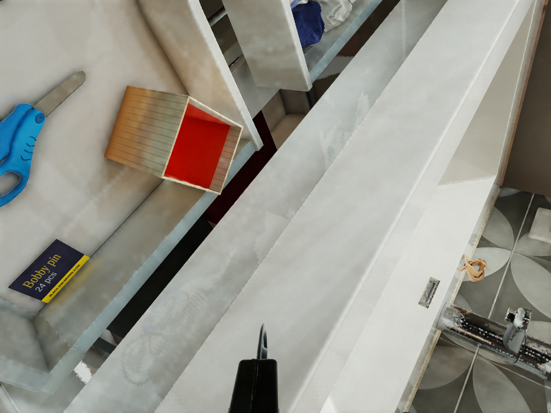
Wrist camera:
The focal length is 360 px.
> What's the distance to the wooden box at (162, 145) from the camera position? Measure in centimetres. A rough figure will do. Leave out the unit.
29
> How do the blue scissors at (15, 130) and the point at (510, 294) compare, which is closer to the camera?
blue scissors at (15, 130)
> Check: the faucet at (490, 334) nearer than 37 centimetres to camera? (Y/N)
N.
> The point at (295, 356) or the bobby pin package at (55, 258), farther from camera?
bobby pin package at (55, 258)
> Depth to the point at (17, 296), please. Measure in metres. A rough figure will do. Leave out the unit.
0.31
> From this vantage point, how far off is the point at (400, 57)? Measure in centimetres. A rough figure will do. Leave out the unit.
40
